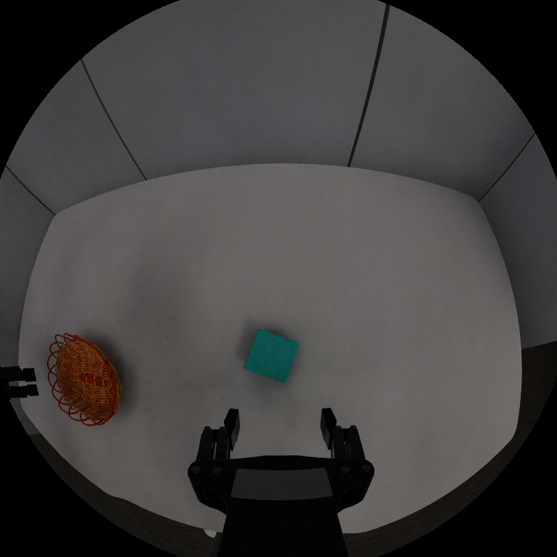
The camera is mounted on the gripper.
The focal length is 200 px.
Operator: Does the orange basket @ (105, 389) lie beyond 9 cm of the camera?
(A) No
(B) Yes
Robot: B
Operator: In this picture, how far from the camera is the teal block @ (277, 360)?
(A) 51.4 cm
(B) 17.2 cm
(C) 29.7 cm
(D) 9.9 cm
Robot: B
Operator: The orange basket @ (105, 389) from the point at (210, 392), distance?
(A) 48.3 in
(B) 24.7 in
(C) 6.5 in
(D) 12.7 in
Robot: C
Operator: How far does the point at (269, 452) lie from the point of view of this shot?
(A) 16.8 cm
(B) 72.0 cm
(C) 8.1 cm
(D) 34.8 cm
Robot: A
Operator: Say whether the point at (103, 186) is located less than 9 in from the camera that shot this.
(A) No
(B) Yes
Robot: A
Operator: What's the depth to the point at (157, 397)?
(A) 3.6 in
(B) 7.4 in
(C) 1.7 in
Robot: B
